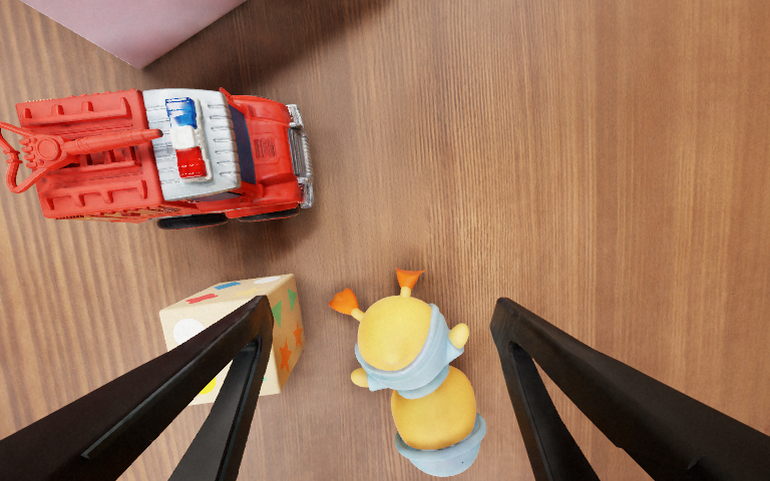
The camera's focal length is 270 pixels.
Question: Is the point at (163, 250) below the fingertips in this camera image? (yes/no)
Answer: No.

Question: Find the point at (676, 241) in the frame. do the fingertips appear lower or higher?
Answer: Lower.

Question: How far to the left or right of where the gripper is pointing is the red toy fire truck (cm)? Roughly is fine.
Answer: 9cm to the left.

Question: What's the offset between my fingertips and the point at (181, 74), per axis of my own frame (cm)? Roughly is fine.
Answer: 12cm to the left, 7cm up and 12cm forward.

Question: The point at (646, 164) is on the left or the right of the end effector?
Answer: Right.

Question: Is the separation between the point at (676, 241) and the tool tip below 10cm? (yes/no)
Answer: No.

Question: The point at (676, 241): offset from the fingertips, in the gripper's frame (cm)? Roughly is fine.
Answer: 20cm to the right, 2cm down and 8cm forward.

